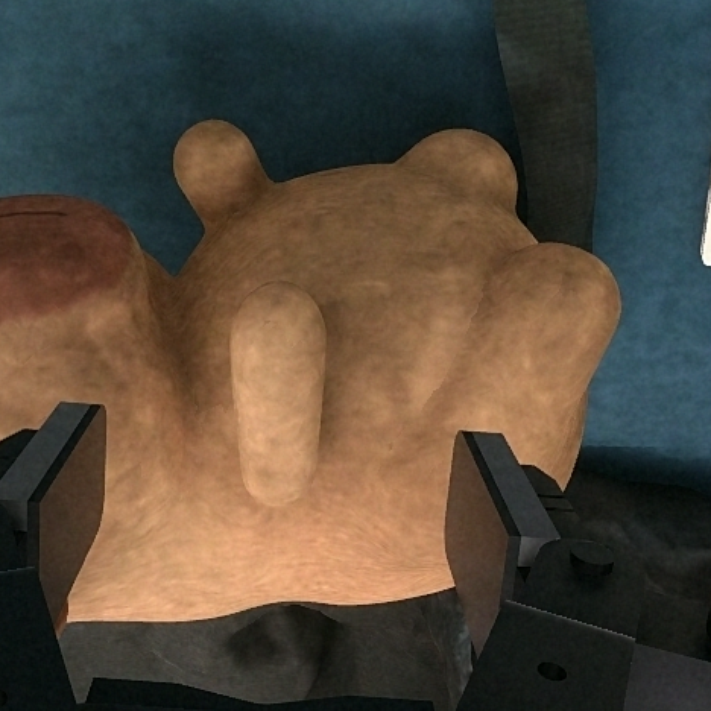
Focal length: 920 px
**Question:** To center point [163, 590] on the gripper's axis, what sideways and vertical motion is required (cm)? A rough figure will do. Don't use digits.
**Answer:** left: three centimetres, then down: seven centimetres

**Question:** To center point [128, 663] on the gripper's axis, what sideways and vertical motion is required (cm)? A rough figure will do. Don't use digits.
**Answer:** left: nine centimetres, then down: twenty-five centimetres

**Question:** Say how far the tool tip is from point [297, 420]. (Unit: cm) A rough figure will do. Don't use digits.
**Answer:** six centimetres

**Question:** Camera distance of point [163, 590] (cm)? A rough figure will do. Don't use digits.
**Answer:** twenty-five centimetres

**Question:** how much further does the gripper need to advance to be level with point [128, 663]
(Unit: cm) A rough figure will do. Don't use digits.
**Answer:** twenty-nine centimetres

